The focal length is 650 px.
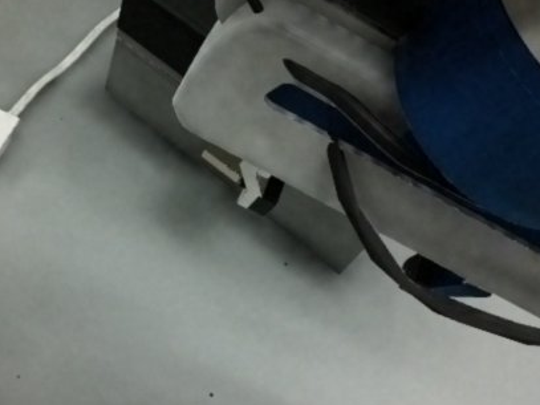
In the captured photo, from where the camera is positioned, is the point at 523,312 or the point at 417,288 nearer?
the point at 417,288

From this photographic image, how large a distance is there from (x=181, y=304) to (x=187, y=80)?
255 mm

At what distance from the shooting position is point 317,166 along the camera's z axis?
24.9cm

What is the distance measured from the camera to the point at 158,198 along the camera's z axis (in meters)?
0.501

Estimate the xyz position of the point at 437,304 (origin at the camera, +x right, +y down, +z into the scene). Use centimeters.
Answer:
(6.0, 3.7, 24.3)

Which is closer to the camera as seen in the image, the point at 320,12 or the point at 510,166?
the point at 510,166

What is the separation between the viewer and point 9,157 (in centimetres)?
47.3

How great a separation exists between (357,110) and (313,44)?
1.01 inches

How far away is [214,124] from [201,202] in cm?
27.0

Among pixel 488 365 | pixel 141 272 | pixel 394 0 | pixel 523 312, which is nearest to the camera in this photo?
pixel 394 0

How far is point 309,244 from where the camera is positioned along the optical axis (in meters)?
0.520

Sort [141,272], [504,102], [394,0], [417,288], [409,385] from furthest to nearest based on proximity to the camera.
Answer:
[409,385] → [141,272] → [417,288] → [394,0] → [504,102]

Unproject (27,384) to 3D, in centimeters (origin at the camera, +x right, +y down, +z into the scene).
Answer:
(-14.9, 11.2, 39.0)

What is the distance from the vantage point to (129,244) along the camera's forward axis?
0.469m

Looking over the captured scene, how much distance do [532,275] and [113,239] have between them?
0.973ft

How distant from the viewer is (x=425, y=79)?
0.630 feet

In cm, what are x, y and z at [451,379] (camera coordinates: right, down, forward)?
(13.6, 13.3, 50.7)

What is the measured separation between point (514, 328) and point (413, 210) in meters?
0.055

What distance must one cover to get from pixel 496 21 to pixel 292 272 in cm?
35.7

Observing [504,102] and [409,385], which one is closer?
[504,102]

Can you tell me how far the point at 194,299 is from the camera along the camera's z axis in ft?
1.523

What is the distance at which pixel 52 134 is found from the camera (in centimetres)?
49.8

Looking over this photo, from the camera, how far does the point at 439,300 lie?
0.243 m
